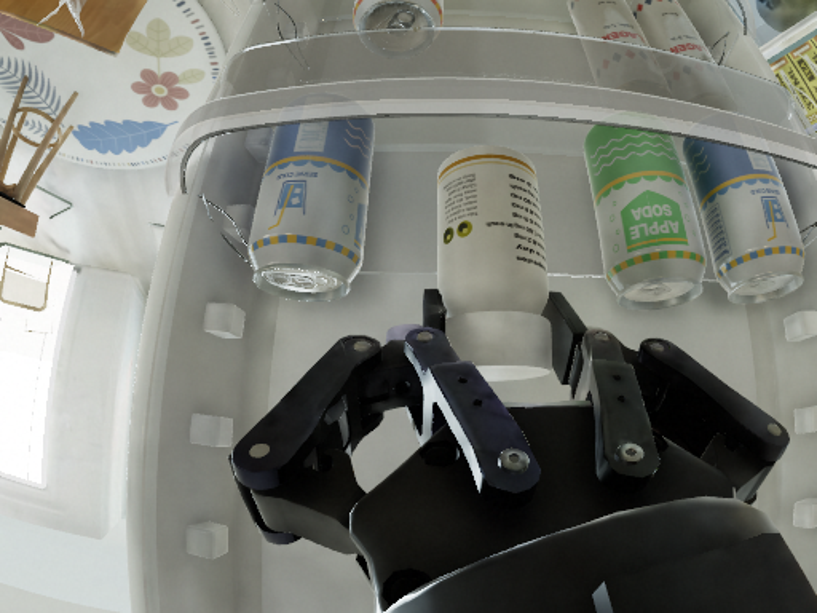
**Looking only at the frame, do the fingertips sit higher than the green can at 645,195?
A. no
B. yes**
A

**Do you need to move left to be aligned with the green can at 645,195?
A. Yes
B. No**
B

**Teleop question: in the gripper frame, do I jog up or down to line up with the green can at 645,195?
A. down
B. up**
B

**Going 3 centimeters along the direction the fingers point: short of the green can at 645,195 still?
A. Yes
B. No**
A

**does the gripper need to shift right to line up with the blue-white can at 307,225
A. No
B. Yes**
A

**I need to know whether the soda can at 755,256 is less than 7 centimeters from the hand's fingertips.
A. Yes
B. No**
B

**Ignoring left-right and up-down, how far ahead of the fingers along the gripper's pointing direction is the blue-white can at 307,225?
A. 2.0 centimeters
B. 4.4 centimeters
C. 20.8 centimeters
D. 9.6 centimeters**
B

